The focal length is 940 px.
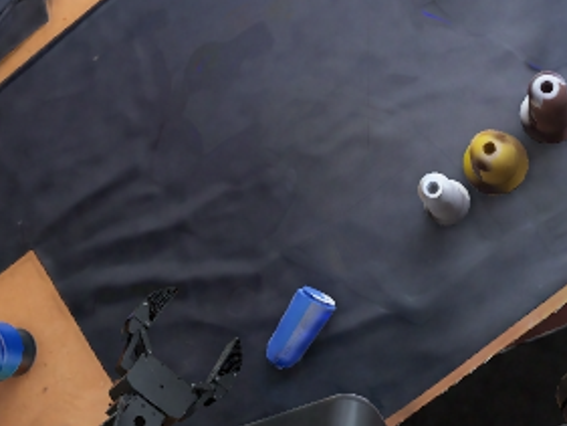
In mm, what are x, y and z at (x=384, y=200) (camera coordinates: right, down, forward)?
(134, -16, 1242)

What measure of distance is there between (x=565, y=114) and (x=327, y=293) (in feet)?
1.261

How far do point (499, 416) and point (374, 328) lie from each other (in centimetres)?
66.0

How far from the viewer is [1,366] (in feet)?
4.215

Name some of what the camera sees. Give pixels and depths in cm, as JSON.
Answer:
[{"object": "small blue thread cone", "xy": [283, 340], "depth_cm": 121.0}, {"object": "thread spool", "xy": [448, 206], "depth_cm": 114.2}]

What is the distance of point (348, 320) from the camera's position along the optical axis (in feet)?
4.042

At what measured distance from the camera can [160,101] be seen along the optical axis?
53.84 inches

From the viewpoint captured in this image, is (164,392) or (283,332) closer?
(164,392)

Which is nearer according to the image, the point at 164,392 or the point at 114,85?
the point at 164,392

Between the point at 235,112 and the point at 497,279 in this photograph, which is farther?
the point at 235,112

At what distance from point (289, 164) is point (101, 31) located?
36.6 cm

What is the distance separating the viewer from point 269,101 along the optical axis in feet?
4.317

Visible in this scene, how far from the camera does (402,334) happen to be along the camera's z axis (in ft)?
3.960

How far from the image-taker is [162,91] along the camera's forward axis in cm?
136.9

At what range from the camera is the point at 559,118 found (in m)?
1.126

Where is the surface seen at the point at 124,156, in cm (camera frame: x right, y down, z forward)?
(-22.9, -8.1, 137.1)

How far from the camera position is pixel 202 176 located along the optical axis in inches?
52.30

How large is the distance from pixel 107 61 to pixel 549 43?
637mm
